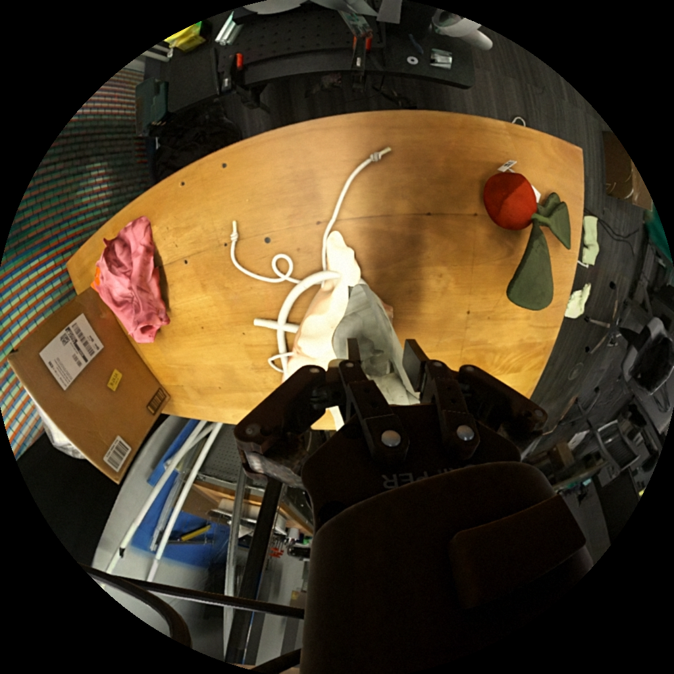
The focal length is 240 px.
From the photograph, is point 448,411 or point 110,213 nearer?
point 448,411

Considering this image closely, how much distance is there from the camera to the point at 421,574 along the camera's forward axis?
0.067ft

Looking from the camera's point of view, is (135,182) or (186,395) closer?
(186,395)

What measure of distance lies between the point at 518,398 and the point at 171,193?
0.464 meters

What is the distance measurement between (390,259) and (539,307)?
0.653 ft

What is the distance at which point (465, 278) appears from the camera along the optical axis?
304mm

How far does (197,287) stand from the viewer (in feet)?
1.171

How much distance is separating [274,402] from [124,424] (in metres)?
0.612

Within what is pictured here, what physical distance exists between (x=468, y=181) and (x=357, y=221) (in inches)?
6.33

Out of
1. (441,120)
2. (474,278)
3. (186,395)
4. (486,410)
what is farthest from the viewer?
(186,395)

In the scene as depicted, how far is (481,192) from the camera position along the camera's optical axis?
0.756ft

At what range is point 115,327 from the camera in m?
0.417

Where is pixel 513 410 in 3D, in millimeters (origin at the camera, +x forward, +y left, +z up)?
(82, -79, -33)

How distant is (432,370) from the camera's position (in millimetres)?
114

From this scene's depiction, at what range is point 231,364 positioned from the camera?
45.3 centimetres

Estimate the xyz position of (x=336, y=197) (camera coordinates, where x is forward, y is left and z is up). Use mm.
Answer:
(264, 0, 176)

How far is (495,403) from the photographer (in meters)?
0.094
